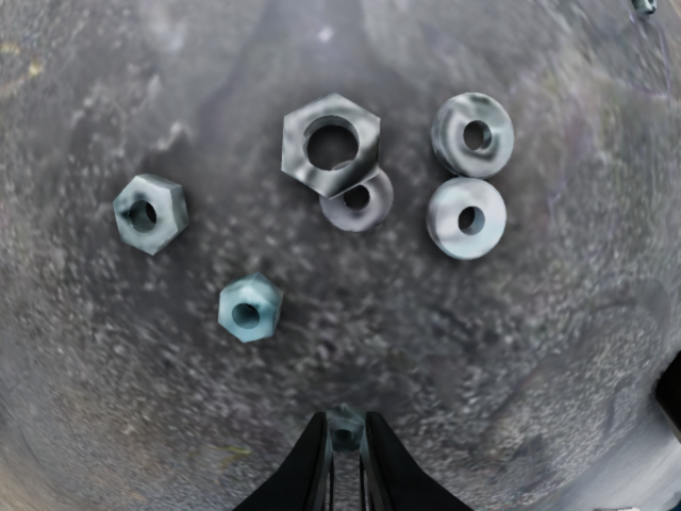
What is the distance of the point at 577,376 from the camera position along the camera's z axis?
0.11m

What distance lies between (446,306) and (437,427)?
0.06 m

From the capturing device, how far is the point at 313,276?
0.308ft

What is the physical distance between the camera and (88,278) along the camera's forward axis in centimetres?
9.4

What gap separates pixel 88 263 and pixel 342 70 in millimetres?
101

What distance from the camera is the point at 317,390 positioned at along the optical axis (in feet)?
0.36

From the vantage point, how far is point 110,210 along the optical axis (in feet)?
0.28

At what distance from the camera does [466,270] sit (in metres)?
0.09

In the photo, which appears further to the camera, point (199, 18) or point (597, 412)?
point (597, 412)

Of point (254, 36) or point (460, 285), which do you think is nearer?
point (254, 36)

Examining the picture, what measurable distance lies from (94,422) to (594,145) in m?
0.24

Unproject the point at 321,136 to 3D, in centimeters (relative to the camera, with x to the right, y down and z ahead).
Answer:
(-0.5, -3.0, 8.1)

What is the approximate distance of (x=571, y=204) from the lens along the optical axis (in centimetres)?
8.7

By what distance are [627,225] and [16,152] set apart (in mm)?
227

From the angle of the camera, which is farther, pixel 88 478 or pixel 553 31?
pixel 88 478

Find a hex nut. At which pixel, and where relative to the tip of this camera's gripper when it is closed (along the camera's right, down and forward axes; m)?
[264, 324], offset (-0.021, -0.033, -0.003)

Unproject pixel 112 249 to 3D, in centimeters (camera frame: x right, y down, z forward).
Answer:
(-7.4, -0.2, 9.0)

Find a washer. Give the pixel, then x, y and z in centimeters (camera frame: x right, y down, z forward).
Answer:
(443, 215), at (2.6, -1.0, 8.1)

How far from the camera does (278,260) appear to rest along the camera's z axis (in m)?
0.09
